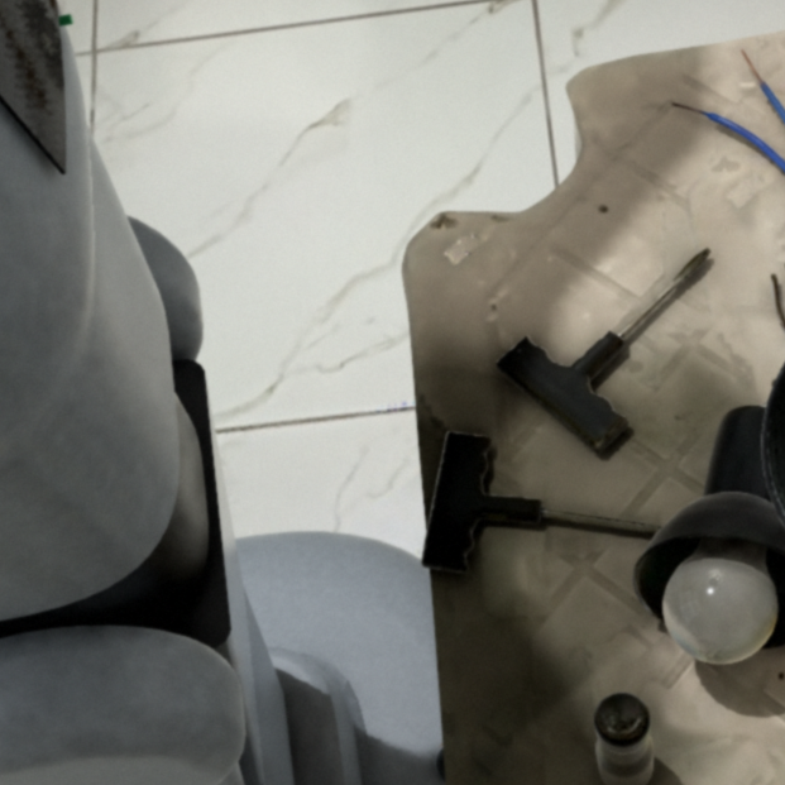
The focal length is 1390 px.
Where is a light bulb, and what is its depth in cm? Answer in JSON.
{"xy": [707, 588], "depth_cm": 68.6}
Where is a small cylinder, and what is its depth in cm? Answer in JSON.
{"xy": [633, 752], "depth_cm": 65.3}
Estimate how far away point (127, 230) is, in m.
0.53
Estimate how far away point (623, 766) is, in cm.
67.6
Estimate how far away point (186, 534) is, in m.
0.62
